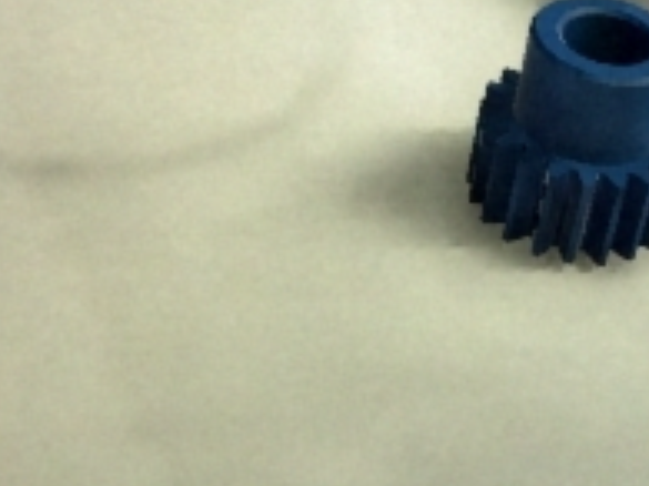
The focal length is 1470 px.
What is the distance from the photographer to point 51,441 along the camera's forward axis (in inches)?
4.95

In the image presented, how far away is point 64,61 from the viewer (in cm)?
16.6

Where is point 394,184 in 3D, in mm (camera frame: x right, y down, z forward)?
(7, -6, 155)

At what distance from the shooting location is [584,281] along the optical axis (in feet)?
0.48

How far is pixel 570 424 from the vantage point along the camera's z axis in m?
0.13

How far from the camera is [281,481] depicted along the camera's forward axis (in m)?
0.12

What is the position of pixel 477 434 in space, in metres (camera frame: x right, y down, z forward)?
(0.014, 0.017, 0.129)

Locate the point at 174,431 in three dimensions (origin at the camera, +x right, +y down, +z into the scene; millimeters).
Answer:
(-12, 16, 127)

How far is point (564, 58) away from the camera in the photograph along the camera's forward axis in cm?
13.8

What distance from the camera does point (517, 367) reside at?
0.14 metres

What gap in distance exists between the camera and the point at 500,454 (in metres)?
0.13

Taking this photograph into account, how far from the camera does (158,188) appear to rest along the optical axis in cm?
15.1
